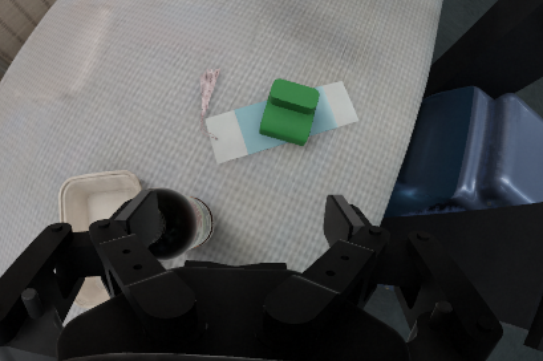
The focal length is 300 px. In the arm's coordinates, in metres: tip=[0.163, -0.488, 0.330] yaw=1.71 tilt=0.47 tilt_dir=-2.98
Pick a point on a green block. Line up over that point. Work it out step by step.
Green block: at (294, 113)
Spot straight below the gripper: (247, 215)
Offset right in the image ≈ 0.058 m
Offset up in the image ≈ 0.129 m
Image right, in the arm's axes = (cos(yaw), sin(yaw)) = (cos(1.71), sin(1.71)) = (-0.139, 0.990)
Image up, in the arm's axes = (-sin(yaw), cos(yaw)) = (-0.990, -0.139)
Move = offset right × image right + offset up × image up = 0.058 × (-0.139, 0.990) + 0.129 × (-0.990, -0.139) = (-0.136, 0.039) m
Target = tip + move = (0.163, -0.488) + (-0.136, 0.039) = (0.027, -0.449) m
Length of the move = √((-0.136)² + 0.039²) = 0.141 m
Lined up before moving (within 0.02 m)? 0.141 ≥ 0.02, so no
